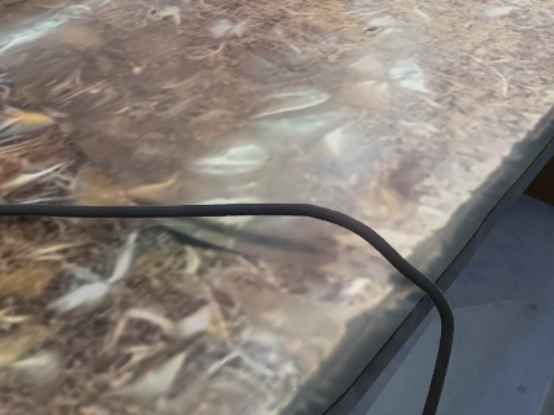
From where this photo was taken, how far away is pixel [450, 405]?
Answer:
About 92 centimeters.
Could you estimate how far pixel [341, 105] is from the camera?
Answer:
About 40 centimeters.
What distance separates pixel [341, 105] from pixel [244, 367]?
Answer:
About 19 centimeters.
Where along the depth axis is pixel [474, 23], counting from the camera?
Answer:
About 47 centimeters.
